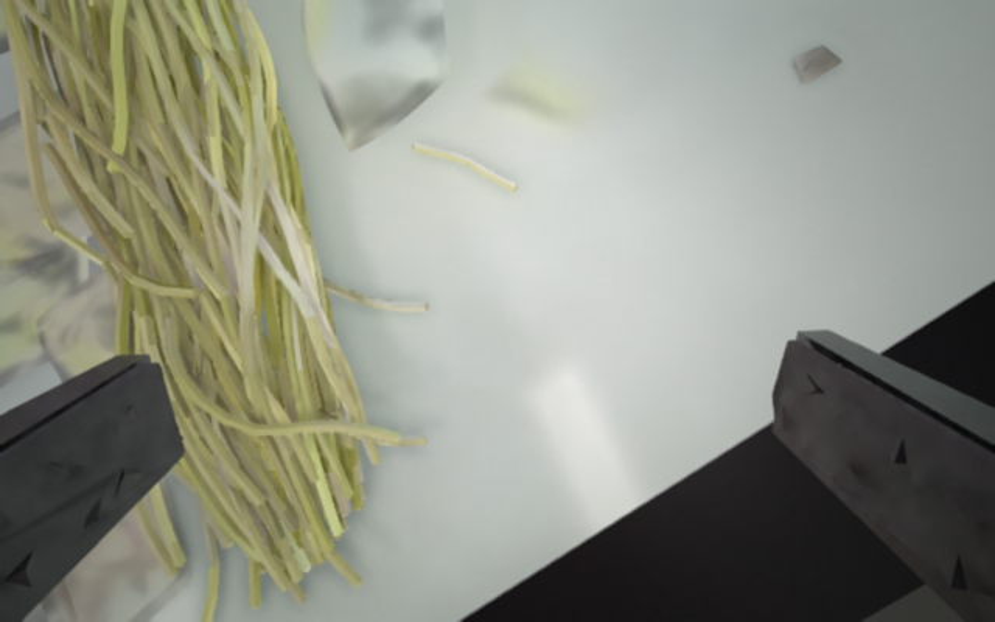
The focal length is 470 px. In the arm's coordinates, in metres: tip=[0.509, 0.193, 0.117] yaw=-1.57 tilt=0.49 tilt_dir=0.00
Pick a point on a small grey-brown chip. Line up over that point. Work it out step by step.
Small grey-brown chip: at (820, 61)
Where the gripper would land: (488, 387)
Offset right in the picture ≈ 0.191 m
Offset up in the picture ≈ 0.174 m
Picture right, in the arm's axes = (cos(yaw), sin(yaw)) = (cos(-1.57), sin(-1.57)) = (0.001, -1.000)
Picture up, in the arm's axes = (-sin(yaw), cos(yaw)) = (1.000, 0.001)
Move = offset right × picture right + offset up × picture up = 0.191 × (0.001, -1.000) + 0.174 × (1.000, 0.001) = (0.174, -0.191) m
Goal = tip + move = (0.509, 0.193) + (0.174, -0.191) = (0.683, 0.002) m
Length of the move = √(0.174² + (-0.191)²) = 0.258 m
Already lined up (within 0.02 m)? 0.258 ≥ 0.02, so no
